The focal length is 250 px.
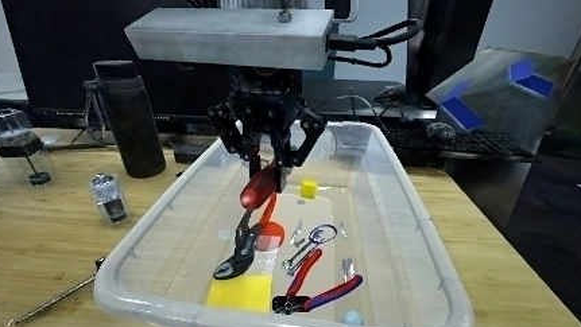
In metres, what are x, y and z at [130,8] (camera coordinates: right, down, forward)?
(-0.376, -0.362, 0.607)

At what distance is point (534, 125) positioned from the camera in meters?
0.851

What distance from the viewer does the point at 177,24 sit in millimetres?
165

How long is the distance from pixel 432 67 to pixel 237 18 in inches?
39.04

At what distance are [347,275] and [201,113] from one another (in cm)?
52.8

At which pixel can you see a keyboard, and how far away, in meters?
(483, 151), 0.559 meters

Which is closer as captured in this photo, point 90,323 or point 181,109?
point 90,323

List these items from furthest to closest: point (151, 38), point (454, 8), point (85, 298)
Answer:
point (454, 8), point (85, 298), point (151, 38)

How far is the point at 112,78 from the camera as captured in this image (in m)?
0.460

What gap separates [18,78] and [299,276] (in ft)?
6.450

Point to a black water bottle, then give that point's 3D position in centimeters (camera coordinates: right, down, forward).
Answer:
(139, 143), at (-30.8, -3.9, 51.7)

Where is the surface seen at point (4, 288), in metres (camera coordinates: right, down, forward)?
(-0.367, 0.162, 0.320)

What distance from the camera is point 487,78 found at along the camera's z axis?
2.929 feet

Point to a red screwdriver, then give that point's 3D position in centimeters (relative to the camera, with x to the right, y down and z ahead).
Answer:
(264, 189), at (-2.9, 3.0, 28.0)

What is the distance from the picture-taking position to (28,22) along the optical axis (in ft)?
2.082

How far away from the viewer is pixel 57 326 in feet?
0.919

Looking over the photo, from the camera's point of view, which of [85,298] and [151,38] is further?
[85,298]

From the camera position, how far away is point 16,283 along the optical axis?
32.7cm

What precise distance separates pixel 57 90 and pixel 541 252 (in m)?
2.283

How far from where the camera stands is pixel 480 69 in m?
0.989
